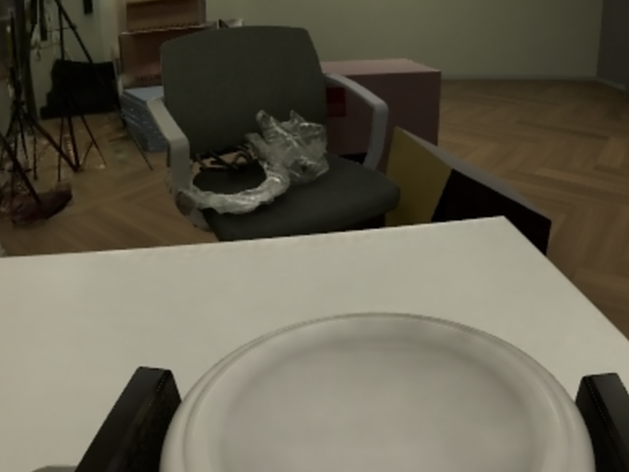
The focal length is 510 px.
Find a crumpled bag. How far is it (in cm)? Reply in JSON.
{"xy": [294, 135], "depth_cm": 127.7}
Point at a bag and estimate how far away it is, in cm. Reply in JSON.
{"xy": [237, 203], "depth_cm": 106.6}
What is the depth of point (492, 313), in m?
0.315
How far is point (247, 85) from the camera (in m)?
1.387
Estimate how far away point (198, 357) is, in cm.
26.8
